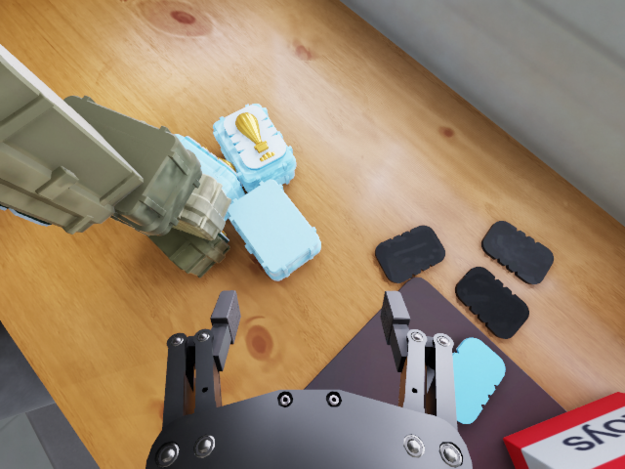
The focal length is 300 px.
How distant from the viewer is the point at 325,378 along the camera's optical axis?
320 millimetres

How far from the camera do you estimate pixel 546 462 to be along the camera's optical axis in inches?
9.87

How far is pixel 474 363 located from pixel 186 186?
12.86 inches

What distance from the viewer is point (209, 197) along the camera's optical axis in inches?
9.97

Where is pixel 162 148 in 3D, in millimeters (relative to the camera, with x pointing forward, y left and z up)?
(196, 99, 57)

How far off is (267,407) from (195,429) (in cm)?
2.1

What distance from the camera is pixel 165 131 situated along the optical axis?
0.200 m

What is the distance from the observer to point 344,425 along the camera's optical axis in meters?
0.090

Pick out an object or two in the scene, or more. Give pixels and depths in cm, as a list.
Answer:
- blue case (264, 213): 31.7 cm
- black plate (514, 241): 36.1 cm

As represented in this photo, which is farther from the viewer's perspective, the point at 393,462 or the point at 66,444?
the point at 66,444

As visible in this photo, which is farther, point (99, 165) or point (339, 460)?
point (99, 165)

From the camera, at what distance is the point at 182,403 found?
0.324 feet

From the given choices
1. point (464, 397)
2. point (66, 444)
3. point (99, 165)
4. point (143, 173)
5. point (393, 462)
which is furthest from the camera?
point (66, 444)

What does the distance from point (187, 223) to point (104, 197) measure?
8.0 centimetres

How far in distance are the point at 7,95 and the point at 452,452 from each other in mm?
186

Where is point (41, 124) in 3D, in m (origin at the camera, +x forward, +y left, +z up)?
(0.120, 0.109, 0.044)

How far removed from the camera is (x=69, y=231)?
0.163 metres

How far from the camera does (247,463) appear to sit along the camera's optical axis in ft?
0.268
